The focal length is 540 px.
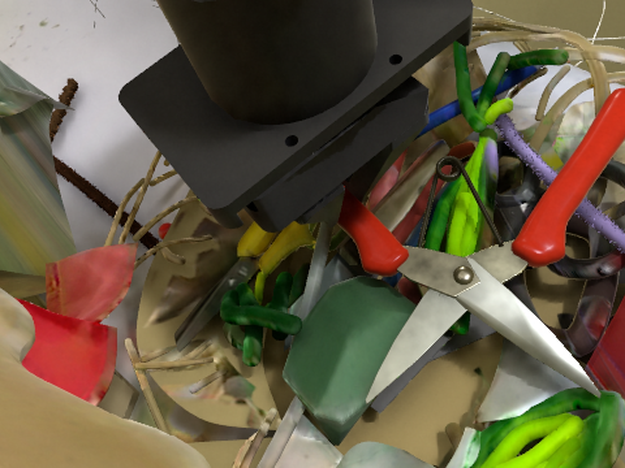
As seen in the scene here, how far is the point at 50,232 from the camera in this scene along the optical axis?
8.62 inches

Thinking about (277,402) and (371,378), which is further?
(277,402)

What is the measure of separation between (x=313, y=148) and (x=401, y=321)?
10.5cm

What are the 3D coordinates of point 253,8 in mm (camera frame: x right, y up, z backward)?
(-13, 51, -121)

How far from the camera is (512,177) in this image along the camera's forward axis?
29.1cm

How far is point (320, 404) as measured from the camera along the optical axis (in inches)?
8.60

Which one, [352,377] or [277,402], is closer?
[352,377]

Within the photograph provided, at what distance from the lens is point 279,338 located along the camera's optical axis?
9.78 inches

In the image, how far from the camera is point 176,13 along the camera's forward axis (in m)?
0.129

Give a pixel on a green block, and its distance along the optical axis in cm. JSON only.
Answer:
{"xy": [339, 367], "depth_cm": 22.1}

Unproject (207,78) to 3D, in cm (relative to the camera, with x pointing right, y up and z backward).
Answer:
(-2.9, 4.4, -15.1)

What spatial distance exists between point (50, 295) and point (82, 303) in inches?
0.50

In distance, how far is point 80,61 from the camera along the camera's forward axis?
41.8cm

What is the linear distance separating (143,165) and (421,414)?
23.4 cm

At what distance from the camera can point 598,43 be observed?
1150 millimetres

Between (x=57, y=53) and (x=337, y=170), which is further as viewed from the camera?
(x=57, y=53)

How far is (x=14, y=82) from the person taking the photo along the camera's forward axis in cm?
23.6

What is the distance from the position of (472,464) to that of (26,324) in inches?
6.72
